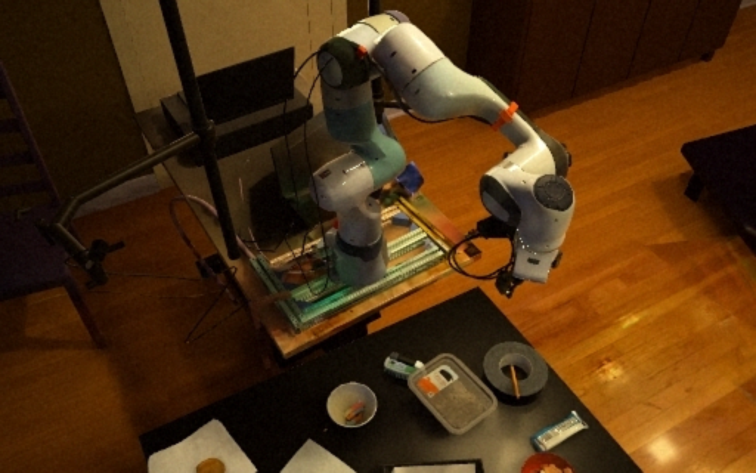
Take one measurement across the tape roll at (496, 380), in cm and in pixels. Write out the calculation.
Actual span ≈ 15.9 cm
Opposite edges: (491, 348), (538, 396)
Span in the image = sqrt((538 - 491)^2 + (396 - 348)^2) = 67 px
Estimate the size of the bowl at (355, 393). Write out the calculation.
Actual span ≈ 11.6 cm
Opposite edges: (326, 407), (376, 407)
Span in the image = 376 - 326 = 50 px
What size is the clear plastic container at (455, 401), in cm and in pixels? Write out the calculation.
Actual span ≈ 18.8 cm
Opposite edges: (426, 363), (479, 422)
Span in the image = sqrt((479 - 426)^2 + (422 - 363)^2) = 79 px
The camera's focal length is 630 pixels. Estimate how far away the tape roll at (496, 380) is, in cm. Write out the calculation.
Depth = focal length * actual span / span in the image = 630 * 15.9 / 67 = 149.5 cm
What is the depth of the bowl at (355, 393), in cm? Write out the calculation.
Depth = focal length * actual span / span in the image = 630 * 11.6 / 50 = 146.2 cm
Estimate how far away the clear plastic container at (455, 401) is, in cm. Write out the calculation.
Depth = focal length * actual span / span in the image = 630 * 18.8 / 79 = 149.9 cm
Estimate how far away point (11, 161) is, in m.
2.305
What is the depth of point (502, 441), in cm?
145.7
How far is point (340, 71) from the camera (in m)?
1.183
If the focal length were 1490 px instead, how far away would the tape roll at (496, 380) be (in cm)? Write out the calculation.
Depth = focal length * actual span / span in the image = 1490 * 15.9 / 67 = 353.6 cm
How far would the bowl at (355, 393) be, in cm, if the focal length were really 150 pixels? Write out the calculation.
Depth = focal length * actual span / span in the image = 150 * 11.6 / 50 = 34.8 cm
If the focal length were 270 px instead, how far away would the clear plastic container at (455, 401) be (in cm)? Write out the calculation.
Depth = focal length * actual span / span in the image = 270 * 18.8 / 79 = 64.3 cm
